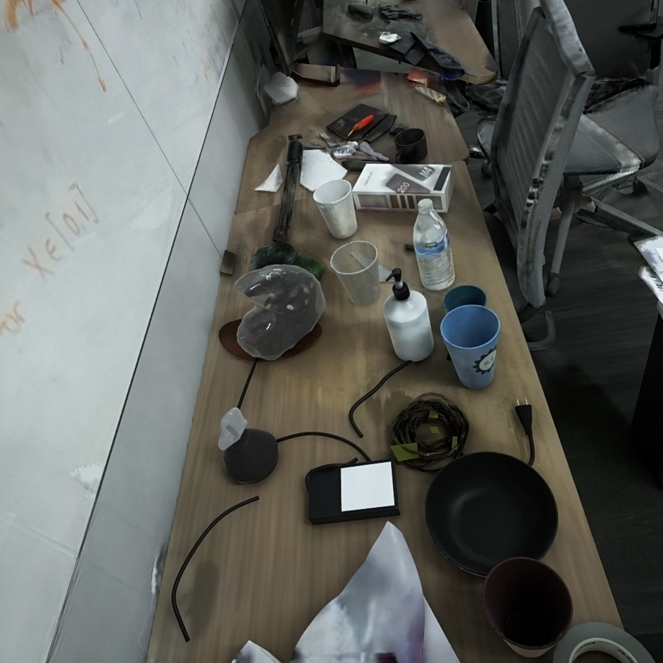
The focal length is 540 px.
> Quick check: width of the power brick seen at (380, 497)?
3.4 inches
> Give an estimate of the overall length of the power brick seen at (380, 497).
5.5 inches
